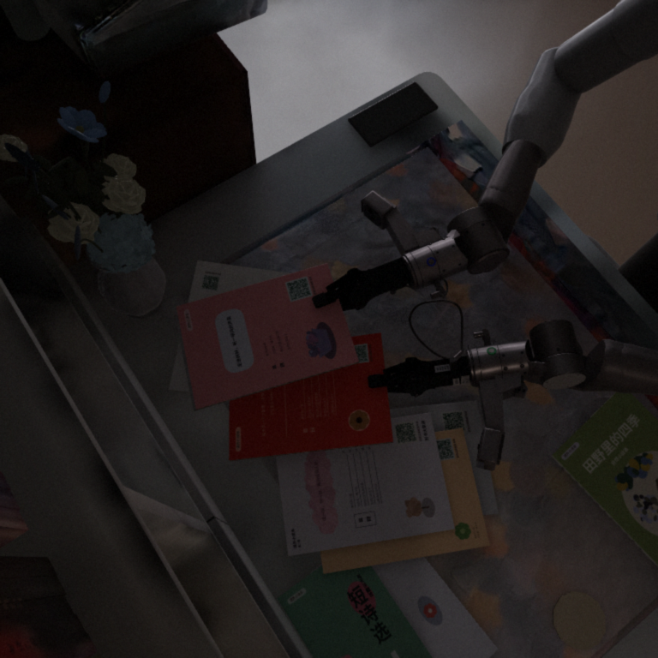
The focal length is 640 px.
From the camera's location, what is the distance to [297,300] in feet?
3.126

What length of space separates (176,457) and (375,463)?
300mm

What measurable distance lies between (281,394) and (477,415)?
30.3cm

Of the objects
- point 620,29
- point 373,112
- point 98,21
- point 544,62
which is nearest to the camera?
point 98,21

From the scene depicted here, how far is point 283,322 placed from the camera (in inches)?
37.00

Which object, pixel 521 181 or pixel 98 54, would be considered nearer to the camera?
pixel 98 54

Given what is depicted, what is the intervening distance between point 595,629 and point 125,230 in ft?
2.757

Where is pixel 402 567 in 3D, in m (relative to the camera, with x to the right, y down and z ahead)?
(0.104, 0.338, 0.908)

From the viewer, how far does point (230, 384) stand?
2.975 feet

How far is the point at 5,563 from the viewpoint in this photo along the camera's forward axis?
0.299 m

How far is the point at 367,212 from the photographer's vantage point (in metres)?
1.013

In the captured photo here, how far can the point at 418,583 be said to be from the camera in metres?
0.902

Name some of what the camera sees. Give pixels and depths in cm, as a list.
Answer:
- flower bouquet (110, 236): 81.6 cm
- beige book (448, 541): 90.7 cm
- pink book (284, 332): 93.2 cm

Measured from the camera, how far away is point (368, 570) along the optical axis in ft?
2.951

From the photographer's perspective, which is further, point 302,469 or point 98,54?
point 302,469

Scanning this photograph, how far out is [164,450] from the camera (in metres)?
0.786

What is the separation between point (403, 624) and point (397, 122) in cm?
83.1

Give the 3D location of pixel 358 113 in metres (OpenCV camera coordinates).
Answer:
(0.054, -0.393, 1.168)
